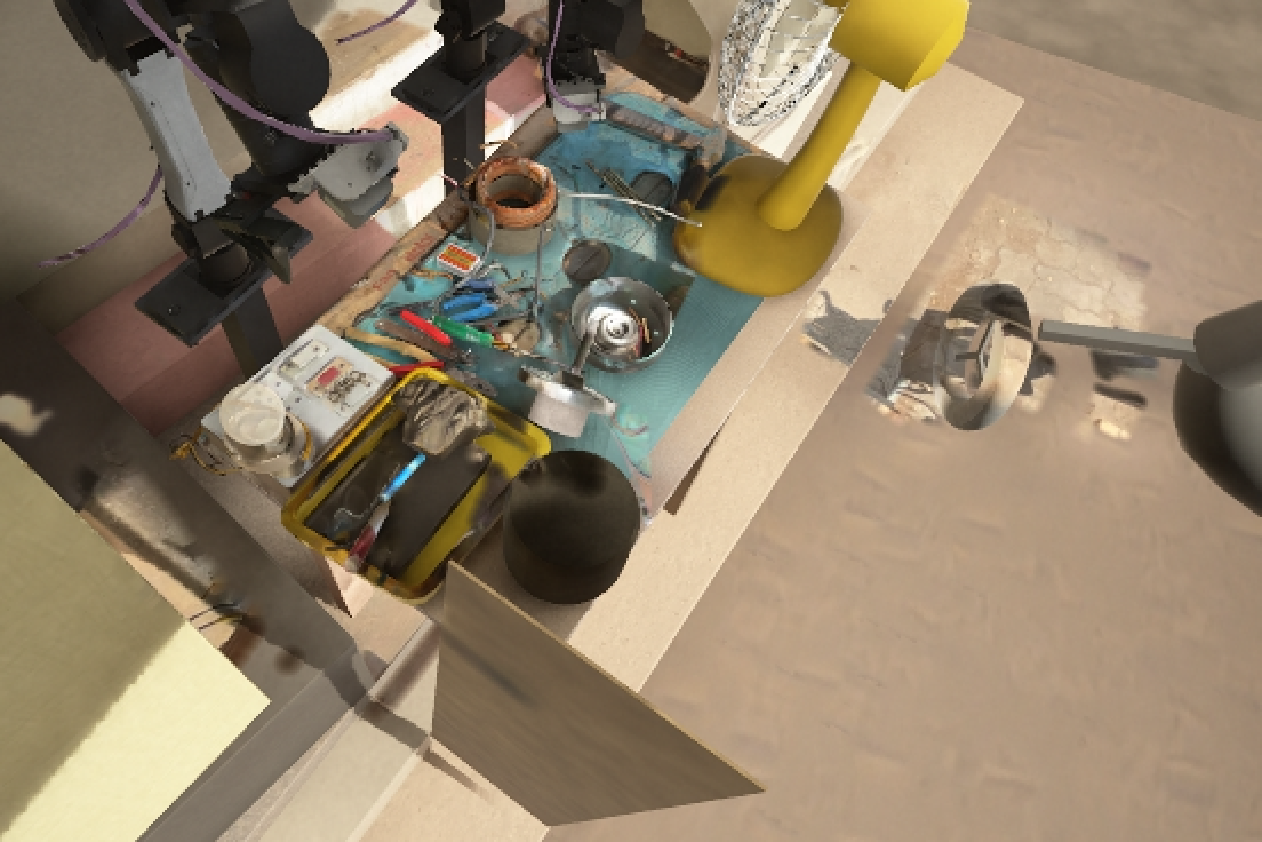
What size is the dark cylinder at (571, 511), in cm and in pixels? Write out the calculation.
Real size ≈ 16.9 cm
Edges: (571, 448), (571, 603)
Size in pixels = 603 - 448 = 155 px
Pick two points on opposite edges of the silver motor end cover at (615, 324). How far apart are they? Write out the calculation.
Real size ≈ 13.7 cm
Edges: (566, 324), (671, 324)
Size in pixels = 671 - 566 = 105 px
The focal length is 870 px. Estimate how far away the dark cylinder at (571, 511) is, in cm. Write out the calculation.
Distance = focal length × real size / size in pixels = 870 × 16.9 / 155 = 94.9 cm
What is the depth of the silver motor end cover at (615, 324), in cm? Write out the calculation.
Distance = focal length × real size / size in pixels = 870 × 13.7 / 105 = 113.5 cm
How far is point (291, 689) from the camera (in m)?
1.428
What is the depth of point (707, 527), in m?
2.187
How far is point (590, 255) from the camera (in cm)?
119.8
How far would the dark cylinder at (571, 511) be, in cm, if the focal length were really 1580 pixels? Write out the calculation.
Distance = focal length × real size / size in pixels = 1580 × 16.9 / 155 = 172.3 cm
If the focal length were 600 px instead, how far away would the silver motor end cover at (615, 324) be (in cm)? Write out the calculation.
Distance = focal length × real size / size in pixels = 600 × 13.7 / 105 = 78.3 cm
